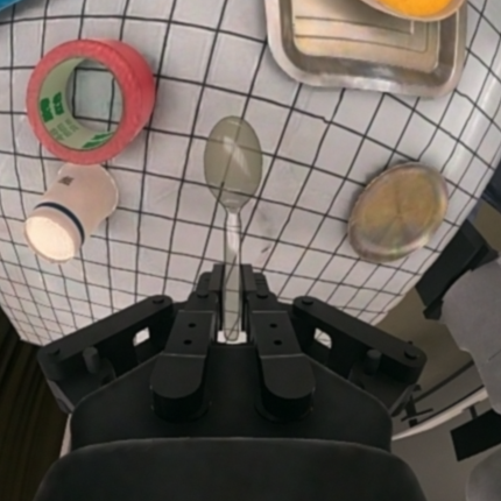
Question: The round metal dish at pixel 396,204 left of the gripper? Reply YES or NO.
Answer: NO

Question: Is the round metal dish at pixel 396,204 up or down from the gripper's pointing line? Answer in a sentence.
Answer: For pointing at the round metal dish at pixel 396,204, the required vertical shift in the gripper's own frame is up.

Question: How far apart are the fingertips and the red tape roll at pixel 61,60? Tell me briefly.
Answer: Estimated at 7.6 in.

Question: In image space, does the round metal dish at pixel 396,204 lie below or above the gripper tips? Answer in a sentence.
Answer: The round metal dish at pixel 396,204 appears above the gripper tips in the shot.

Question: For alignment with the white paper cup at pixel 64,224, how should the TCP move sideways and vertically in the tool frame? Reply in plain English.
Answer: 5.1 in to the left and 1.0 in up to line up with the white paper cup at pixel 64,224.

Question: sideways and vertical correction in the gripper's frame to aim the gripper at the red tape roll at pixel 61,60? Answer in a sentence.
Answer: To line the gripper up with the red tape roll at pixel 61,60 in its own frame, it should move 4.7 in to the left and 5.9 in up.

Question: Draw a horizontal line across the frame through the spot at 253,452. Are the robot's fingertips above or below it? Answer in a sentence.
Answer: The robot's fingertips appear above the spot at 253,452 in the frame.

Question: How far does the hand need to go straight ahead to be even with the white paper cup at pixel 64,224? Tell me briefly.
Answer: 1.7 in ahead.

